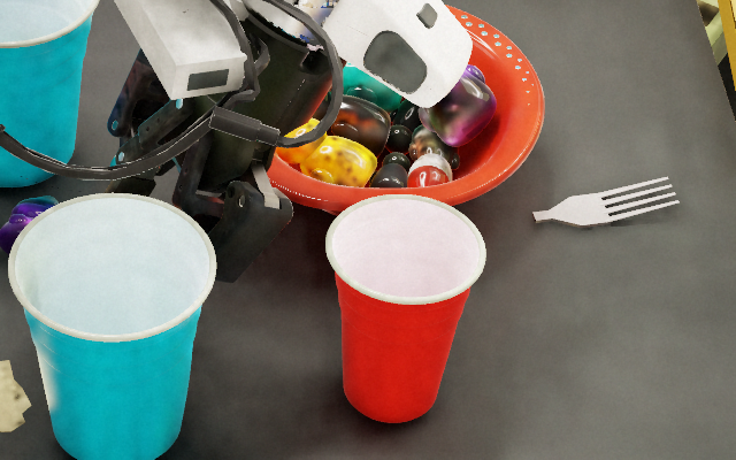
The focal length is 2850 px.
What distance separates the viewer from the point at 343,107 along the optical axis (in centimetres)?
153.8

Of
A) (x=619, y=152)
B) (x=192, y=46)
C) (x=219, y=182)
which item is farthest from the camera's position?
(x=619, y=152)

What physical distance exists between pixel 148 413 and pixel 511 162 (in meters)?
0.256

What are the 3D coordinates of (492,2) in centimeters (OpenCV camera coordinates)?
(7.3, -13.3, 166.6)

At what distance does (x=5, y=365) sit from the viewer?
143.8cm

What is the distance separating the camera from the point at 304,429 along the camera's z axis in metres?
1.416

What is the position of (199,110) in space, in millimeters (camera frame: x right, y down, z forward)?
(-84, -59, 1419)

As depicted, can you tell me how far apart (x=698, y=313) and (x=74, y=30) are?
356 millimetres

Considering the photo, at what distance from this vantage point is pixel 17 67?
1455 millimetres

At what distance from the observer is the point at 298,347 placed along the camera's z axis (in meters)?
1.457

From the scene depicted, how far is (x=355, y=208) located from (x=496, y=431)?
0.441 feet

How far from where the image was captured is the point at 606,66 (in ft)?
5.345

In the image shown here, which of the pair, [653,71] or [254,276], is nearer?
[254,276]

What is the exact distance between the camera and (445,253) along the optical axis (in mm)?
1408

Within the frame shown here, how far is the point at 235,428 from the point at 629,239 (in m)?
0.252

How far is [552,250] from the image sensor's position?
1.517 m

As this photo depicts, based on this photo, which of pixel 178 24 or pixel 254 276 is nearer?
pixel 178 24
